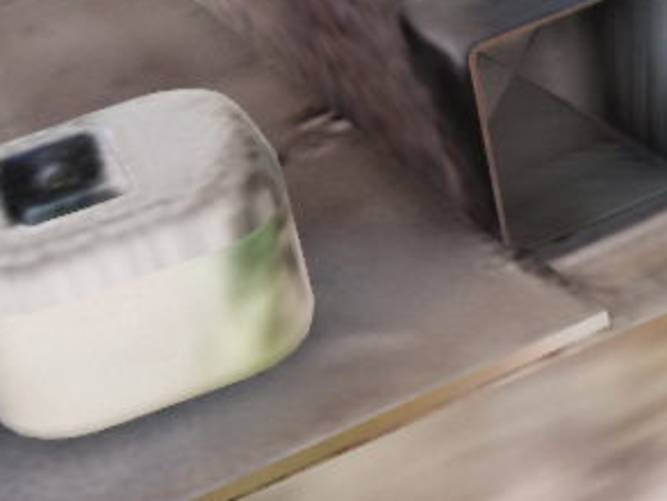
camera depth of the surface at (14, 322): 28.9 cm
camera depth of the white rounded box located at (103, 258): 28.7 cm
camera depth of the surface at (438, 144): 34.0 cm
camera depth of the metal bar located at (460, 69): 31.5 cm
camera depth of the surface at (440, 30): 31.9 cm
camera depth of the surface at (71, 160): 30.9 cm
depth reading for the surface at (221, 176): 29.5 cm
